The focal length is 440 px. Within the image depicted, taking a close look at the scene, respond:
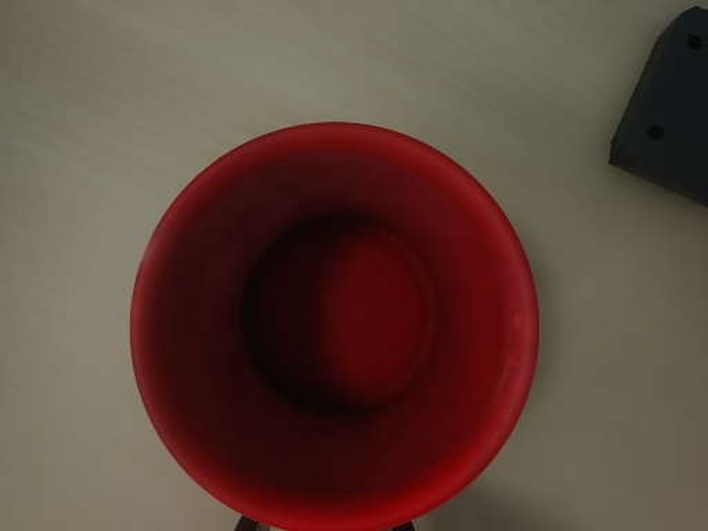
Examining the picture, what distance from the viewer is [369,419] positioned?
0.154m

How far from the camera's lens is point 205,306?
127 mm

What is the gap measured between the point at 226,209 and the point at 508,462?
0.454ft

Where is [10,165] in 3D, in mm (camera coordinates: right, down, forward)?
(-137, -40, 177)

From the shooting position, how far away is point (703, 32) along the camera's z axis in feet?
0.563

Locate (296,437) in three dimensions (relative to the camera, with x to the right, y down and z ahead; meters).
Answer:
(-0.017, 0.051, 0.131)

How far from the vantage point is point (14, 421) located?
168mm

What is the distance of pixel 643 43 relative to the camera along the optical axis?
7.17 inches

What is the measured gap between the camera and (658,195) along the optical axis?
6.95 inches

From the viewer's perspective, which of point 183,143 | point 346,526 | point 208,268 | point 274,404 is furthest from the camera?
point 183,143

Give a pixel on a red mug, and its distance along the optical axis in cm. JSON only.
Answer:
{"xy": [327, 318], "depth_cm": 16.9}

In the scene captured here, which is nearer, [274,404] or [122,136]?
[274,404]

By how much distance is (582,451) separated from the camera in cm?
16.8

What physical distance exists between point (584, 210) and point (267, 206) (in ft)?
0.411

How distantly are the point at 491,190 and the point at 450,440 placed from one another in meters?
0.108

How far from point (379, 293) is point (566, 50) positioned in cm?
12.6

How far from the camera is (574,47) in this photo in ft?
0.596

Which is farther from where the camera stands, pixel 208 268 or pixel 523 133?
pixel 523 133
